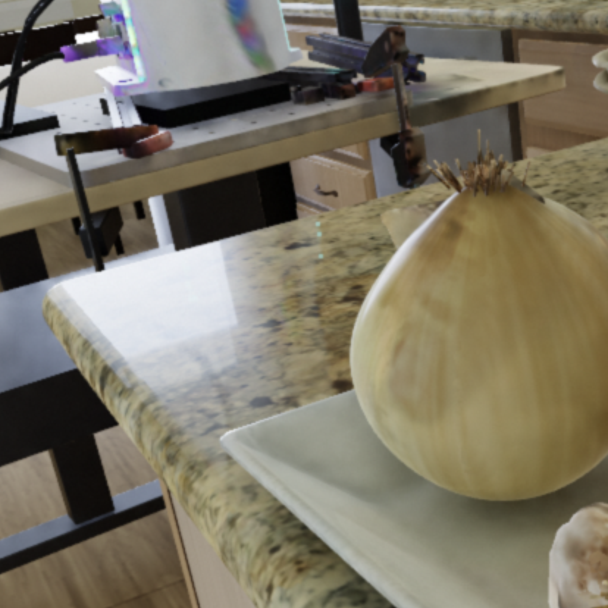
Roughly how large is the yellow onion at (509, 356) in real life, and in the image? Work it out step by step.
Real size ≈ 9.5 cm
Edge pixels: (390, 237), (607, 454)
Size in the image = √((607 − 390)² + (454 − 237)²) = 307 px
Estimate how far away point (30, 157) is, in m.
0.947
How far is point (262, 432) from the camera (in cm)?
37.4
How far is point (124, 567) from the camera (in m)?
2.152
